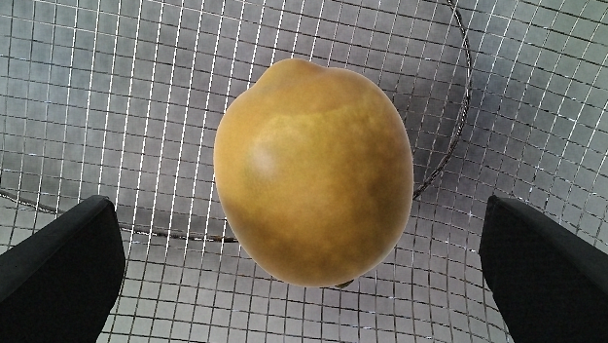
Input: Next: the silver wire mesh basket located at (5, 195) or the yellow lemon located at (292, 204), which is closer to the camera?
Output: Between the silver wire mesh basket located at (5, 195) and the yellow lemon located at (292, 204), the one that comes first in depth is the yellow lemon.
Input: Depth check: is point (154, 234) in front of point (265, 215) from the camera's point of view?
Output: No
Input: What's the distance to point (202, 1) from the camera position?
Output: Point (202, 1) lies at roughly 6.3 inches from the camera.
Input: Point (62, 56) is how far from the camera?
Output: Measured from the camera, point (62, 56) is 6.5 inches away.
